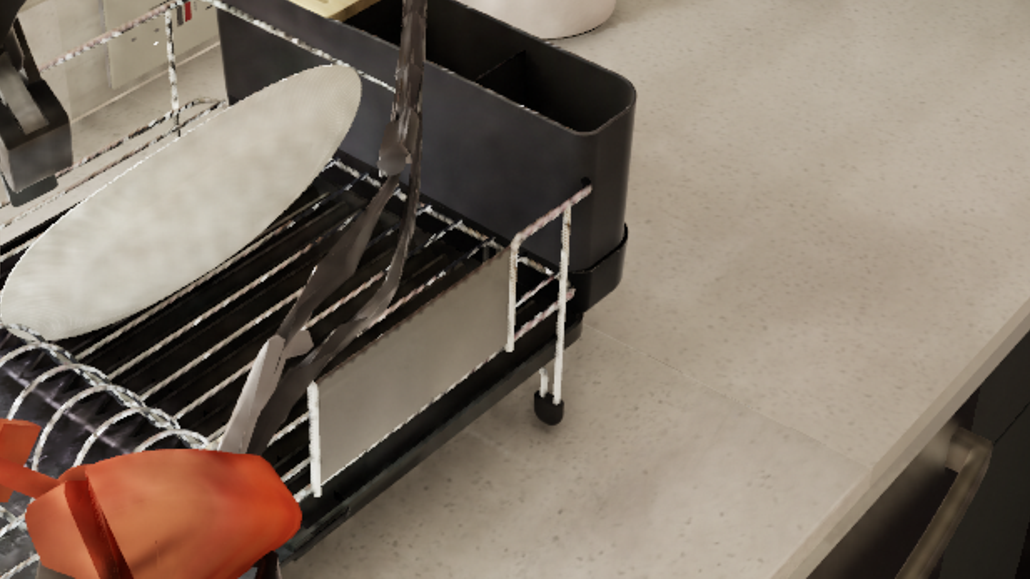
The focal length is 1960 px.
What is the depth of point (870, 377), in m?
1.218
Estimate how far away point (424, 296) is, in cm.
115.5
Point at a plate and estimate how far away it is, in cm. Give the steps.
Pixel: (127, 226)
Edge pixels: (7, 325), (360, 95)
Span in the image = √((360 - 7)² + (325 - 95)²) = 421 px
Real span ≈ 22.2 cm
Depth = focal length · real span / span in the image = 1960 · 22.2 / 421 = 103.4 cm
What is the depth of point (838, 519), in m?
1.136
